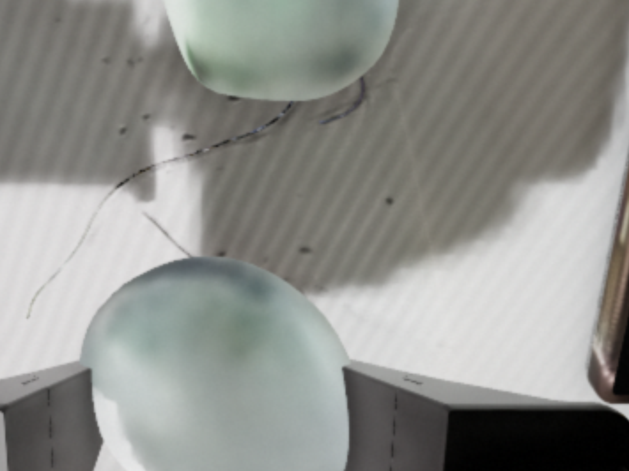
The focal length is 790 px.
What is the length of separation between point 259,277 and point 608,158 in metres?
0.140

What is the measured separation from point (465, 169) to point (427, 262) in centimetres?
3.4

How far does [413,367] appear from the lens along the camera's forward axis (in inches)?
11.33

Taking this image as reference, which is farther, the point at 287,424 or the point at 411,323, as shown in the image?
the point at 411,323

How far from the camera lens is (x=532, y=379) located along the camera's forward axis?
297 mm

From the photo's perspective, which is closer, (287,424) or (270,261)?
(287,424)

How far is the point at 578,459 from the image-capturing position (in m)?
0.125

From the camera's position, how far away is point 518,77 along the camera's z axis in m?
0.243

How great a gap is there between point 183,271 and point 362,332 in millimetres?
124

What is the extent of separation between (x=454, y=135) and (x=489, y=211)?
30 mm

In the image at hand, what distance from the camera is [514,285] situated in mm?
277

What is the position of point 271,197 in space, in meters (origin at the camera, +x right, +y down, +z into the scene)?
(-0.014, -0.012, 0.250)

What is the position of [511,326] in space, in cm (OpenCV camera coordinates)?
(6.7, 3.1, 28.5)

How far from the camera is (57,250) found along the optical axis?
0.814 feet

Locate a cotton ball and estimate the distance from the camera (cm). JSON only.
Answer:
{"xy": [259, 427], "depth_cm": 15.8}

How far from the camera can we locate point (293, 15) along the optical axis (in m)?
0.180

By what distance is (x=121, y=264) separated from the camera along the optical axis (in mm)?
254

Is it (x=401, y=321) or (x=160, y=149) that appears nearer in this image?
(x=160, y=149)
